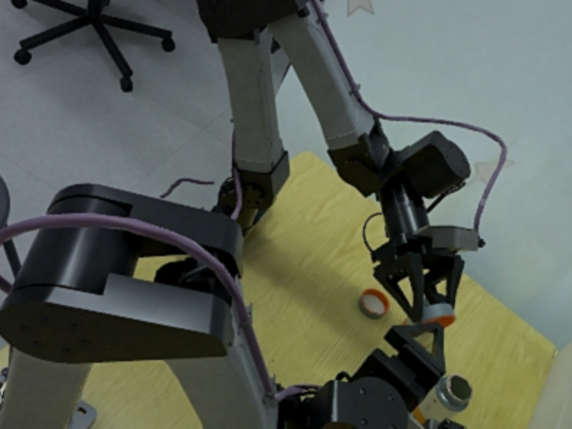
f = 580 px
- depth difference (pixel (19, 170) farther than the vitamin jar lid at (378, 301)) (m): 0.9
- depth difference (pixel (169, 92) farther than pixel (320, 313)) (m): 1.4
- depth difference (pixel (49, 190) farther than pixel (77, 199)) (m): 1.5
